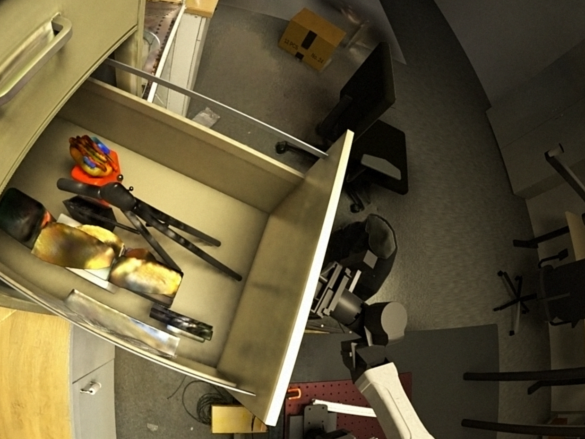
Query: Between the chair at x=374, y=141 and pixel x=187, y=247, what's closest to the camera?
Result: Pixel x=187, y=247 is in front.
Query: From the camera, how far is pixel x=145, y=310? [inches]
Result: Depth: 19.1 in.
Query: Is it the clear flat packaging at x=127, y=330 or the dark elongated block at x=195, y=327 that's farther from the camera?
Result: The farther one is the dark elongated block.
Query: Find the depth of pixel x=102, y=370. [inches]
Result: About 35.1 in from the camera.
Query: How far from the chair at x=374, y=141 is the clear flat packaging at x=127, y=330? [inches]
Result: 62.5 in
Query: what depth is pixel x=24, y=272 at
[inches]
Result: 16.1 in.
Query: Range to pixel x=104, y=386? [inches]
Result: I'd say 35.4 in.
